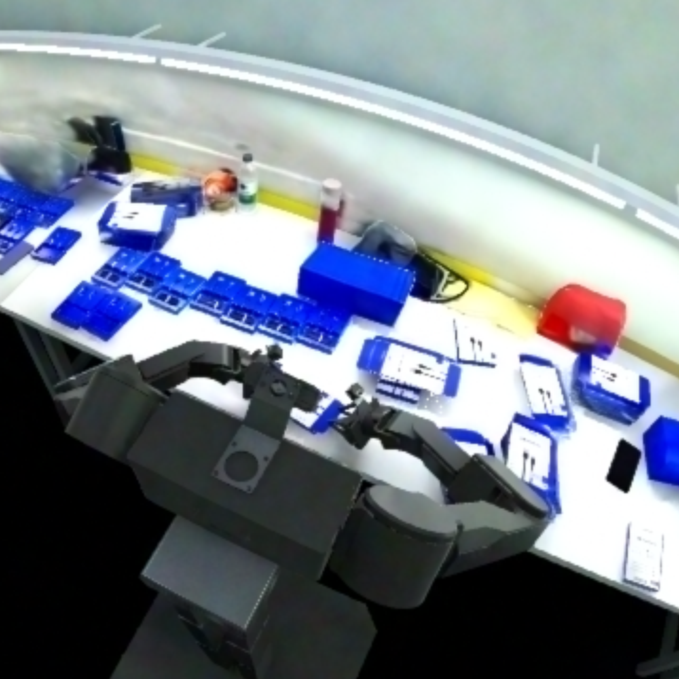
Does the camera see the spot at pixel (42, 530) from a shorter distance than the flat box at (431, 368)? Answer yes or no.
No

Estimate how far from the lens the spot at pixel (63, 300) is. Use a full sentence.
Looking through the camera, the spot at pixel (63, 300) is about 1.41 m away.

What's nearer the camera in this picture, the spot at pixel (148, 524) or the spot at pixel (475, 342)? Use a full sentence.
Of the spot at pixel (148, 524) and the spot at pixel (475, 342), the camera is closer to the spot at pixel (475, 342).

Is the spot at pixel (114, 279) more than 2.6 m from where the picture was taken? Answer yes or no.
No

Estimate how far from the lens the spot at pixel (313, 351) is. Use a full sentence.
Along the camera's viewing axis, the spot at pixel (313, 351) is 1.40 m out.

